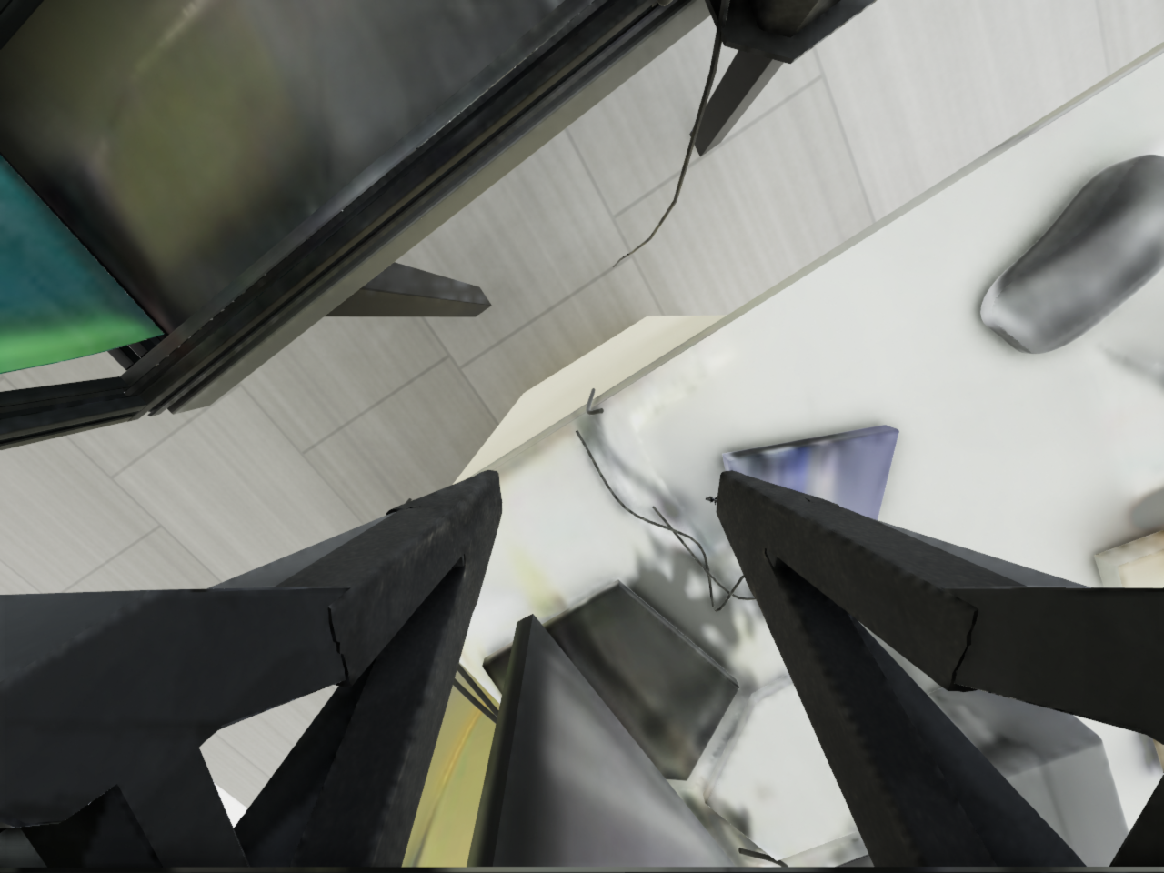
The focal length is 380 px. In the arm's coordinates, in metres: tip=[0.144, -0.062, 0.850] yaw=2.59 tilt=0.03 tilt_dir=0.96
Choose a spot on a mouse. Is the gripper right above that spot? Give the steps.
Mouse: at (1091, 234)
Spot straight below the gripper: (585, 337)
Gap right in the image ~ 0.262 m
Gap up in the image ~ 0.091 m
Image right, in the arm's axes = (cos(yaw), sin(yaw)) = (cos(2.59), sin(2.59)) = (-0.852, 0.524)
Image up, in the arm's axes = (-sin(yaw), cos(yaw)) = (-0.524, -0.852)
Move = gap right * image right + gap up * image up = 0.262 * (-0.852, 0.524) + 0.091 * (-0.524, -0.852) = (-0.271, 0.060) m
New position = tip + move = (0.144, -0.062) + (-0.271, 0.060) = (-0.127, -0.002) m
Length of the move = sqrt((-0.271)**2 + 0.060**2) = 0.278 m
Lined up (within 0.02 m)? 0.278 >= 0.02, so no
